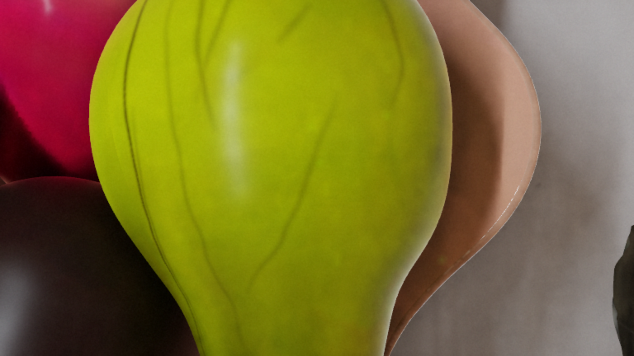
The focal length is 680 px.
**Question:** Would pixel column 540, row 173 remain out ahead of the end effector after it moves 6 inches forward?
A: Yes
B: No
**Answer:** B: No

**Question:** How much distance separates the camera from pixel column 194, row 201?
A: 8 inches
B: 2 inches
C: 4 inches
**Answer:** C: 4 inches

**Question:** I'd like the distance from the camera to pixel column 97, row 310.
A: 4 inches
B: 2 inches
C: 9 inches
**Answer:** A: 4 inches

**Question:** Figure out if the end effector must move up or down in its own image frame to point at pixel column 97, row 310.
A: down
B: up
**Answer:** A: down

